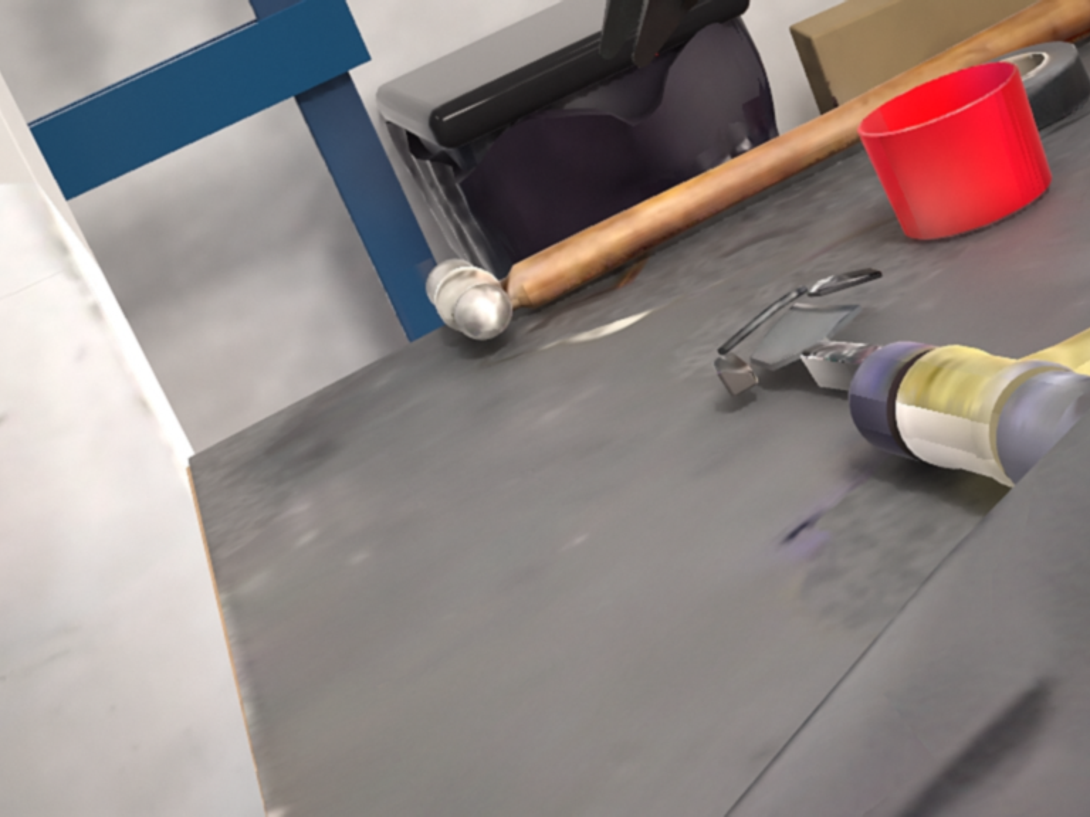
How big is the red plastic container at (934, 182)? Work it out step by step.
True size ≈ 5.5 cm
Edges: (883, 185), (1034, 120)
Size in the image = √((1034 − 883)² + (185 − 120)²) = 164 px
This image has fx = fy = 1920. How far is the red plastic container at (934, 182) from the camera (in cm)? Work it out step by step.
Distance from the camera = focal length × true size ÷ size in the image = 1920 × 5.5 ÷ 164 = 64.4 cm
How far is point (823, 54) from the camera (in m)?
2.618
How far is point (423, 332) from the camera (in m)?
2.539
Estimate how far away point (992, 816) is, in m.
0.291
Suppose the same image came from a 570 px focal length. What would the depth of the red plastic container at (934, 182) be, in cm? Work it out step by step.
Distance from the camera = focal length × true size ÷ size in the image = 570 × 5.5 ÷ 164 = 19.1 cm
